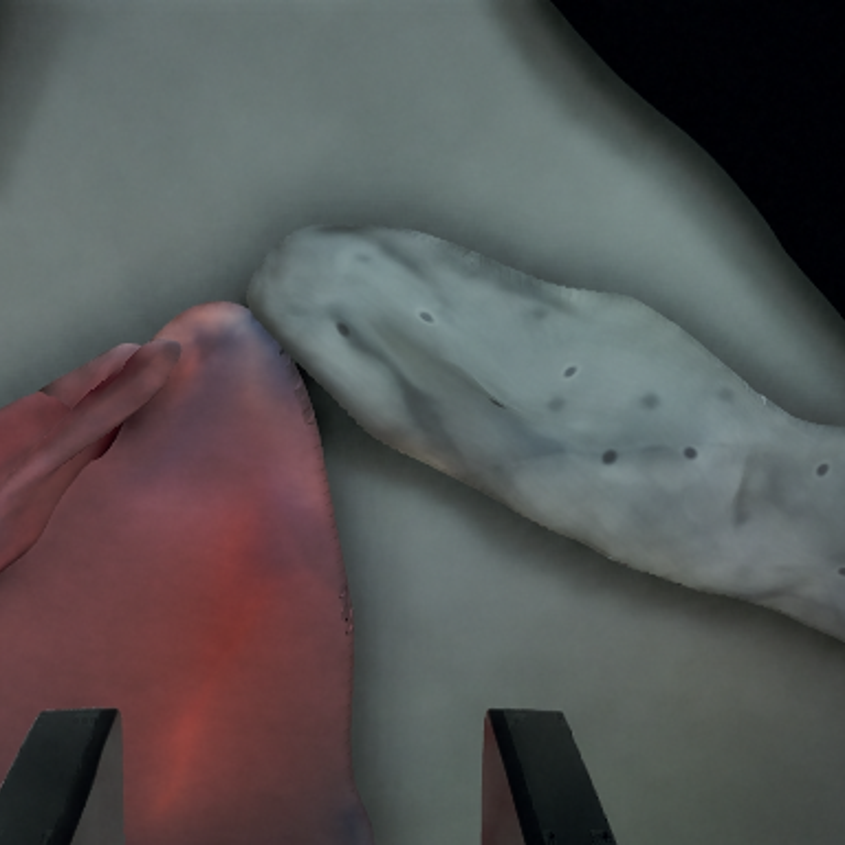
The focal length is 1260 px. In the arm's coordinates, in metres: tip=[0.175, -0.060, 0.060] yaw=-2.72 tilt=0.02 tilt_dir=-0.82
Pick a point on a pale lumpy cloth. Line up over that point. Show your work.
Pale lumpy cloth: pixel (665, 450)
Where the gripper would land: (319, 588)
Offset right in the picture ~ 0.045 m
Offset up in the picture ~ 0.019 m
Picture right, in the arm's axes = (cos(yaw), sin(yaw)) = (cos(-2.72), sin(-2.72)) = (-0.912, -0.409)
Picture up, in the arm's axes = (-sin(yaw), cos(yaw)) = (0.409, -0.912)
Move = offset right * picture right + offset up * picture up = 0.045 * (-0.912, -0.409) + 0.019 * (0.409, -0.912) = (-0.033, -0.036) m
New position = tip + move = (0.175, -0.060) + (-0.033, -0.036) = (0.142, -0.096) m
Length of the move = sqrt((-0.033)**2 + (-0.036)**2) = 0.049 m
Lined up before moving (within 0.02 m)? 0.049 >= 0.02, so no
